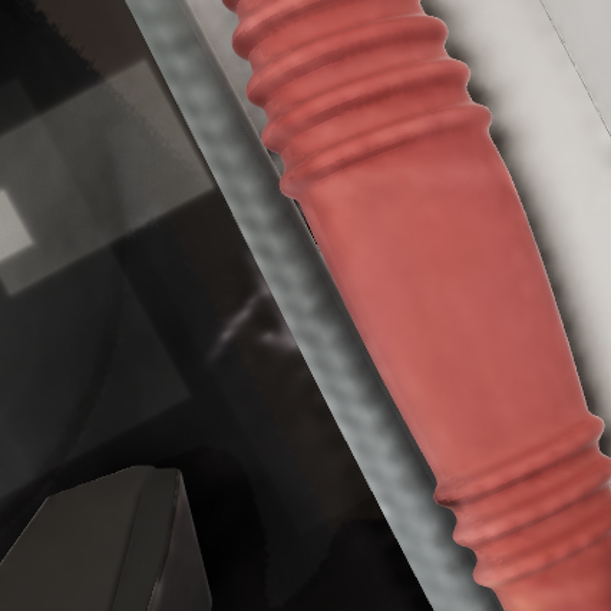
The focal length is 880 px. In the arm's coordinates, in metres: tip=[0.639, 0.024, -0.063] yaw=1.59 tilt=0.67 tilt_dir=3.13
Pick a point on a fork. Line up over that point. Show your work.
Fork: at (327, 22)
Going straight down, the gripper lands at: (423, 535)
Offset right in the picture ≈ -0.010 m
Offset up in the picture ≈ 0.053 m
Picture right, in the arm's axes = (cos(yaw), sin(yaw)) = (cos(1.59), sin(1.59)) = (-0.019, 1.000)
Picture up, in the arm's axes = (-sin(yaw), cos(yaw)) = (-1.000, -0.019)
Move = offset right * picture right + offset up * picture up = -0.010 * (-0.019, 1.000) + 0.053 * (-1.000, -0.019) = (-0.053, -0.011) m
Target = tip + move = (0.639, 0.024) + (-0.053, -0.011) = (0.586, 0.013) m
Length of the move = sqrt((-0.053)^2 + (-0.011)^2) = 0.054 m
Lined up already (within 0.02 m)? 0.054 >= 0.02, so no
